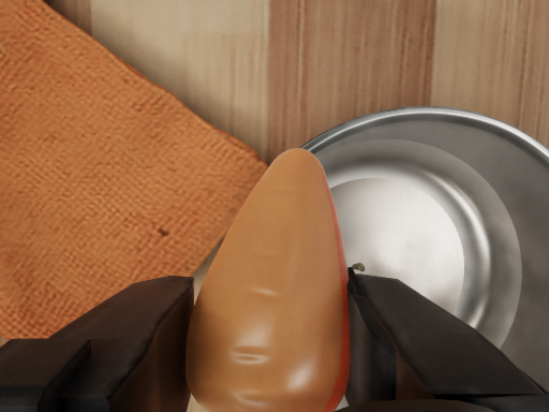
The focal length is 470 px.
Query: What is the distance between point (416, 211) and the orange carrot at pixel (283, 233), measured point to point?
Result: 10.7 cm.
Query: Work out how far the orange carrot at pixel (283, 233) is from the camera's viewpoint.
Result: 8.4 cm.
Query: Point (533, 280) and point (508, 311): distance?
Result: 1.7 cm.
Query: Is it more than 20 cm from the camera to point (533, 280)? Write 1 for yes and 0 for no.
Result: 0
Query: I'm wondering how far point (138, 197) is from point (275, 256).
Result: 8.9 cm.
